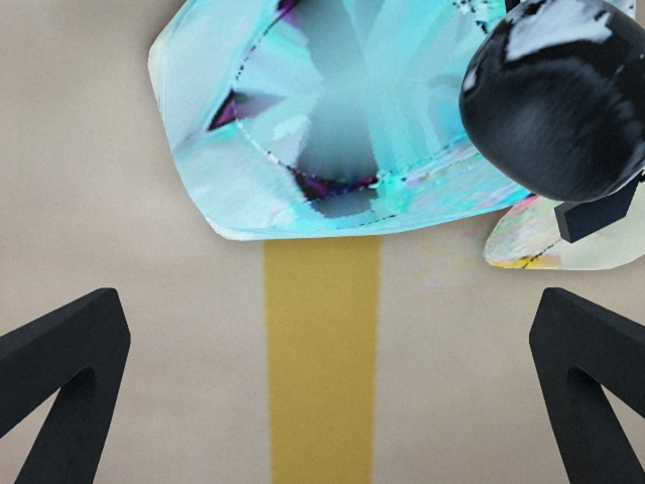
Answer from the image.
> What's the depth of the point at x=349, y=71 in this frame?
Around 0.161 metres.
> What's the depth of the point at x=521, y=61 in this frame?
Around 0.138 metres.
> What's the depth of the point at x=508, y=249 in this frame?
Around 0.209 metres.
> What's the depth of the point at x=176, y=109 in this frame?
Around 0.169 metres.
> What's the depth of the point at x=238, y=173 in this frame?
Around 0.174 metres.
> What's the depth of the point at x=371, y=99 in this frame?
Around 0.164 metres.
